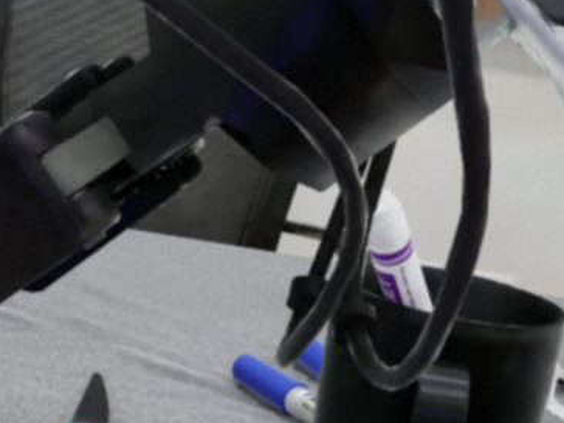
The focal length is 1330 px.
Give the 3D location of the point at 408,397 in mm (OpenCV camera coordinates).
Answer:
(42, 63, 461)

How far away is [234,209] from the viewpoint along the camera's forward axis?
1.717 m

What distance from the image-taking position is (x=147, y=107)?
27.4cm

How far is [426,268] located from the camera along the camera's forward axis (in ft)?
1.747

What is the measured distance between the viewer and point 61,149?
0.823ft

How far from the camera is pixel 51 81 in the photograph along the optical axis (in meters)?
1.668

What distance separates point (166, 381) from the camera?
67.7 cm

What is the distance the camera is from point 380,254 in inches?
17.65

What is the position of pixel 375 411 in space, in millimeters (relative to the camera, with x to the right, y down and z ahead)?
(32, 68, 467)

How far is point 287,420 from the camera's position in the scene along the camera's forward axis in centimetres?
65.0

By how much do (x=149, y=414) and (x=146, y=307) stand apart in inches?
7.60

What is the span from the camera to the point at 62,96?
292mm

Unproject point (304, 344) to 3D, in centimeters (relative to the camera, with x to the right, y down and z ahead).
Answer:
(0.5, 2.9, 29.9)
